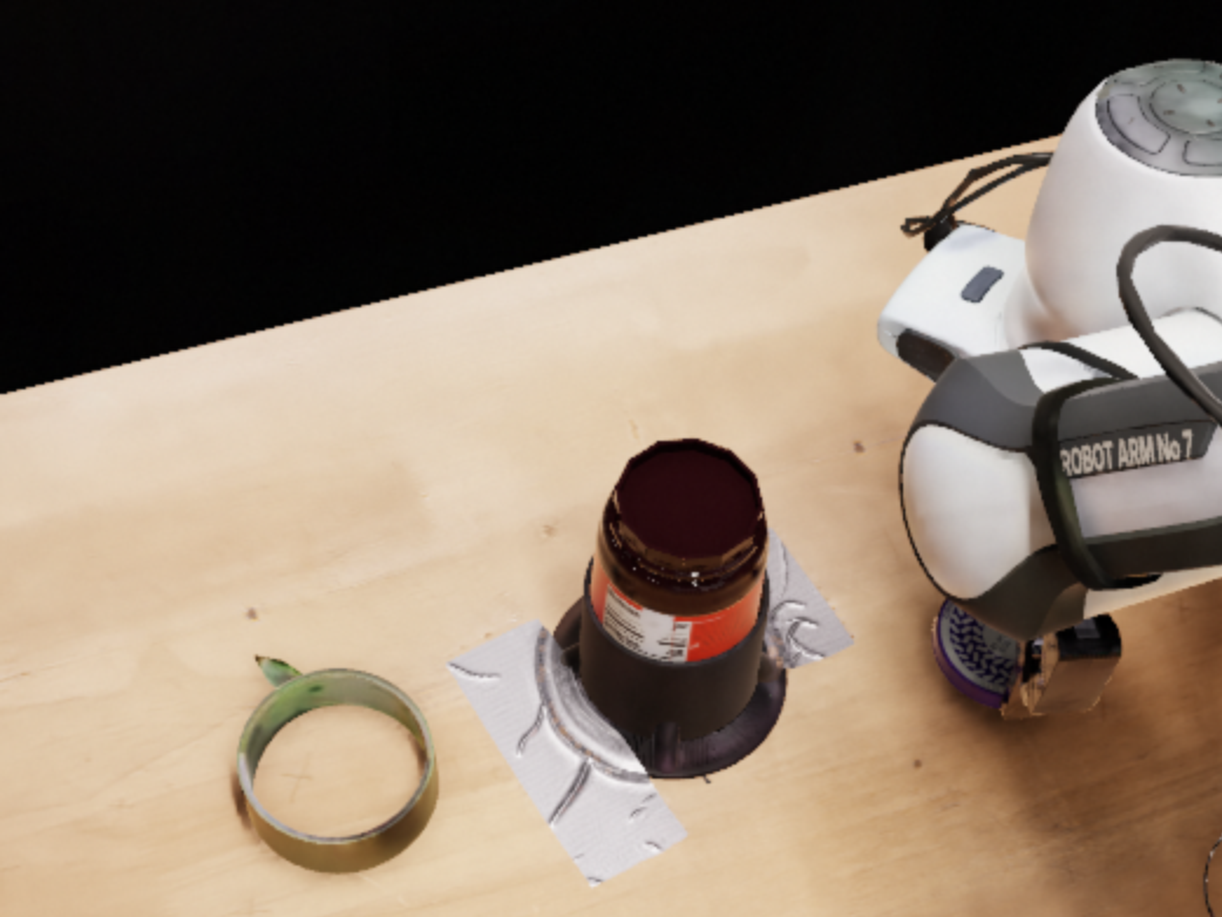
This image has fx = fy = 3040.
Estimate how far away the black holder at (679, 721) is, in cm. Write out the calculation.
Real span ≈ 10.0 cm
Edge pixels: (561, 662), (787, 681)
Apparent span = sqrt((787 - 561)^2 + (681 - 662)^2) = 227 px
Depth = focal length * real span / apparent span = 3040 * 10.0 / 227 = 133.9 cm
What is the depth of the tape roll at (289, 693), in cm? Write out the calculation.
Real span ≈ 8.8 cm
Edge pixels: (323, 872), (352, 668)
Apparent span = sqrt((352 - 323)^2 + (872 - 668)^2) = 206 px
Depth = focal length * real span / apparent span = 3040 * 8.8 / 206 = 129.9 cm
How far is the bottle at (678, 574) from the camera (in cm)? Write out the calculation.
Real span ≈ 9.3 cm
Edge pixels: (669, 660), (694, 438)
Apparent span = sqrt((694 - 669)^2 + (660 - 438)^2) = 223 px
Depth = focal length * real span / apparent span = 3040 * 9.3 / 223 = 126.8 cm
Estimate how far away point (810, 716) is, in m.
1.327
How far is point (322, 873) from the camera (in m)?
1.256
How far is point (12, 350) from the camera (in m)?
1.758
